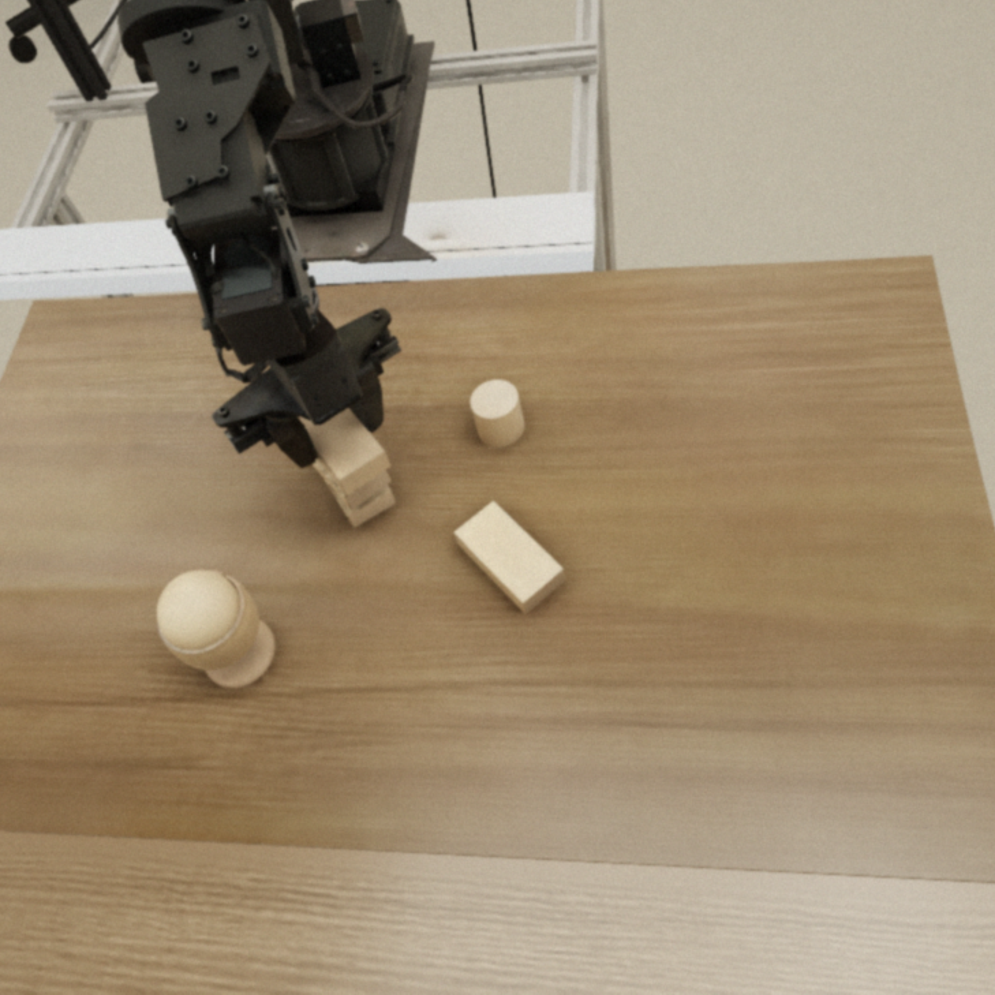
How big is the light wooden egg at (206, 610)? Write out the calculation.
Actual span ≈ 4.0 cm
Edges: (156, 610), (238, 610)
Span in the image = 238 − 156 = 82 px
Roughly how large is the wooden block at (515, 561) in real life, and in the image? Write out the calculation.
Actual span ≈ 6.2 cm
Edges: (472, 517), (547, 594)
Span in the image = √((547 − 472)² + (594 − 517)²) = 107 px
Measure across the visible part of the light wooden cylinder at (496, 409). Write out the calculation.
Actual span ≈ 4.1 cm
Edges: (489, 381), (506, 446)
Span in the image = √((506 − 489)² + (446 − 381)²) = 67 px
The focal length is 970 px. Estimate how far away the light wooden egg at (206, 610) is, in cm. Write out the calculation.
Distance = focal length × actual span ÷ span in the image = 970 × 4.0 ÷ 82 = 47.3 cm
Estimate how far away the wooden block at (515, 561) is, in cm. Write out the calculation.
Distance = focal length × actual span ÷ span in the image = 970 × 6.2 ÷ 107 = 56.2 cm
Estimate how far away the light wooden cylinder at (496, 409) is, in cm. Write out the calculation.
Distance = focal length × actual span ÷ span in the image = 970 × 4.1 ÷ 67 = 59.4 cm
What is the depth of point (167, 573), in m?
0.579
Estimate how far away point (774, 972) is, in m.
0.304
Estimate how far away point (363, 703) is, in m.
0.515
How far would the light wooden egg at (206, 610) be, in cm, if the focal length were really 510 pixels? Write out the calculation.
Distance = focal length × actual span ÷ span in the image = 510 × 4.0 ÷ 82 = 24.9 cm
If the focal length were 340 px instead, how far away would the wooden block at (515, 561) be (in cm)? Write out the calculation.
Distance = focal length × actual span ÷ span in the image = 340 × 6.2 ÷ 107 = 19.7 cm
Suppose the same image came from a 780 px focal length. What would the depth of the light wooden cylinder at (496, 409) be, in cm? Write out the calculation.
Distance = focal length × actual span ÷ span in the image = 780 × 4.1 ÷ 67 = 47.7 cm
